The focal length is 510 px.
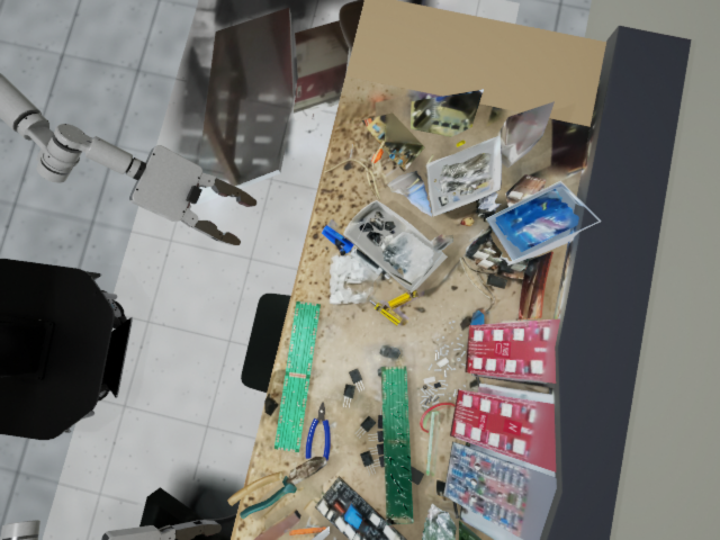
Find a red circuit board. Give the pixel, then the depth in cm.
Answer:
(482, 422), 98.9 cm

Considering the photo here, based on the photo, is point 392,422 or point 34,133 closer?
point 392,422

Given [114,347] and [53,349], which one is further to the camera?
[114,347]

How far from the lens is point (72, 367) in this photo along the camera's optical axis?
1.540 m

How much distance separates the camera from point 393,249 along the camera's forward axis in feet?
3.369

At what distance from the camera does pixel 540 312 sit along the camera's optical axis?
3.298 feet

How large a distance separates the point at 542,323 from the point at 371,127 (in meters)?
0.538

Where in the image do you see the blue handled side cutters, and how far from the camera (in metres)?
(326,449), 1.012 metres

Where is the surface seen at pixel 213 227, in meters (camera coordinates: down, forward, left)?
(-0.110, 1.329, 0.383)

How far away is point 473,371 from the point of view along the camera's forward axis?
38.95 inches

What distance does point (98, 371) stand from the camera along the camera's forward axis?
1536mm

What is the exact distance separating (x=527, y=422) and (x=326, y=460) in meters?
0.399

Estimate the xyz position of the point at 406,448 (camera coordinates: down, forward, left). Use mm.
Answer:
(350, 1001, -92)

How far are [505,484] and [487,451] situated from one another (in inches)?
2.62

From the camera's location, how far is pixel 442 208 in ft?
3.498

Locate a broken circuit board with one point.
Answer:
(446, 117)

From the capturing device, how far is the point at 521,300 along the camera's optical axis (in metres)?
1.020

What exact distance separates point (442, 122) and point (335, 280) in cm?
41.2

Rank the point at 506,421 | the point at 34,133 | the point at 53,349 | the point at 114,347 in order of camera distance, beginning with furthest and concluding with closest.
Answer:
1. the point at 114,347
2. the point at 53,349
3. the point at 34,133
4. the point at 506,421

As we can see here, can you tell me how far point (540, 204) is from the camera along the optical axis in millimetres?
1026

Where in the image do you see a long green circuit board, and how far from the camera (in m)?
[295,370], 1.030 m
